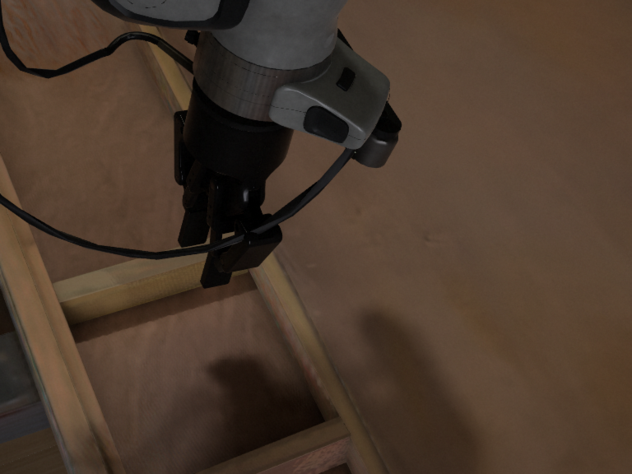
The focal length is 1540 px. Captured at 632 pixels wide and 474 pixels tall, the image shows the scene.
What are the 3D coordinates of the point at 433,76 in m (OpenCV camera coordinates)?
(0.107, -0.146, 1.398)

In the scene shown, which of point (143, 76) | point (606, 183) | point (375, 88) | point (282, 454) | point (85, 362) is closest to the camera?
point (375, 88)

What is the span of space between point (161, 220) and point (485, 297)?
0.940 feet

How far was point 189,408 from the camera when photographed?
1.20m

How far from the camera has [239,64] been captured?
981 mm

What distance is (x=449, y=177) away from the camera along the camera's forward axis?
4.327ft

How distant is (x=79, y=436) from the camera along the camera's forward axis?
3.690ft

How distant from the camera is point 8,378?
121.3 centimetres

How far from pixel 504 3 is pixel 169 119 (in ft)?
1.13

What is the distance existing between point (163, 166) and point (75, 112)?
0.339 ft

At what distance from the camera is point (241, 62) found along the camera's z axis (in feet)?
3.21

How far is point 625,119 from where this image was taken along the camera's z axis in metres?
1.38

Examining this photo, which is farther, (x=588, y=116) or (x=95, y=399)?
(x=588, y=116)

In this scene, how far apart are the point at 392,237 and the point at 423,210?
0.04m

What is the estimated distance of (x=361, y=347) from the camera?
1194 mm

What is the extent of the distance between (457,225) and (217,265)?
0.25 m

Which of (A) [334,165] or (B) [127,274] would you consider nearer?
(A) [334,165]

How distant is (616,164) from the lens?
4.412 ft

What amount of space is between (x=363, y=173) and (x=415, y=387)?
223 millimetres

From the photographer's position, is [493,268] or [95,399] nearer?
[95,399]

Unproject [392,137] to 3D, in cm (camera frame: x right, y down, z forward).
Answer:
(5.2, -6.9, 105.5)

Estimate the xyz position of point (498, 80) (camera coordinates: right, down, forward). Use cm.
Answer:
(16.6, -14.3, 140.2)

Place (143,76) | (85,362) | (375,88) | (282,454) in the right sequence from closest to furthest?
(375,88) → (282,454) → (85,362) → (143,76)
